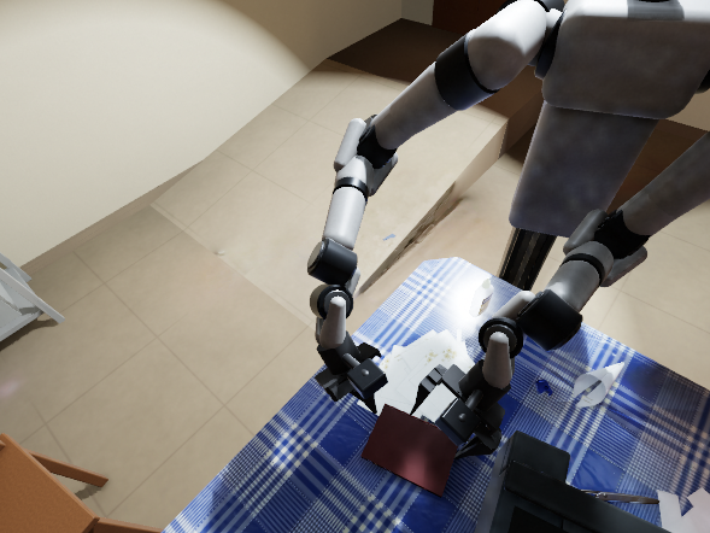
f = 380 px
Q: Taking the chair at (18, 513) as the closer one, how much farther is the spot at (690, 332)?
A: 0.62 m.
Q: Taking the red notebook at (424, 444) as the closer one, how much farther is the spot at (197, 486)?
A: 0.66 m.
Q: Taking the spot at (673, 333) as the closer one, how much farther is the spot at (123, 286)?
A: 0.43 m.
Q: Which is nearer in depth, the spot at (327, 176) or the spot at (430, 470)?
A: The spot at (430, 470).
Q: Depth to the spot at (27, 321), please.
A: 1.74 m.
